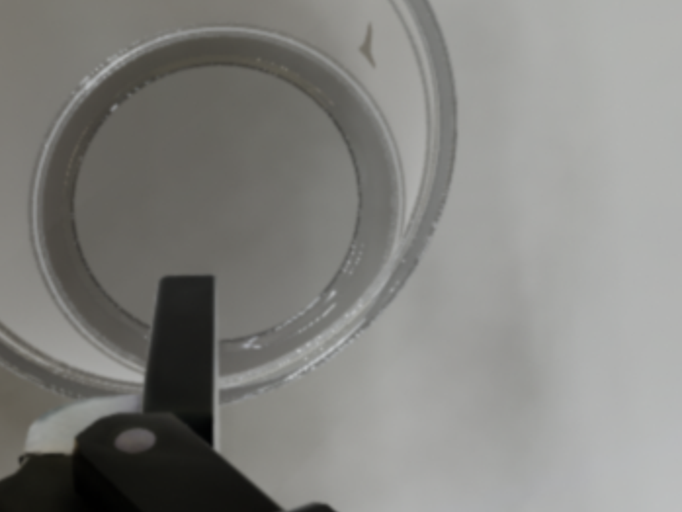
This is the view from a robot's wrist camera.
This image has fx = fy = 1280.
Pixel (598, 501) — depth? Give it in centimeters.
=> Roughly 31.5 centimeters.
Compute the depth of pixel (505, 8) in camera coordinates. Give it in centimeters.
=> Roughly 34.0 centimeters.
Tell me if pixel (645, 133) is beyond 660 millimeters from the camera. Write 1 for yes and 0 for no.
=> 0
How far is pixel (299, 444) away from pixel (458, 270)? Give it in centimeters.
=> Roughly 6.0 centimeters.
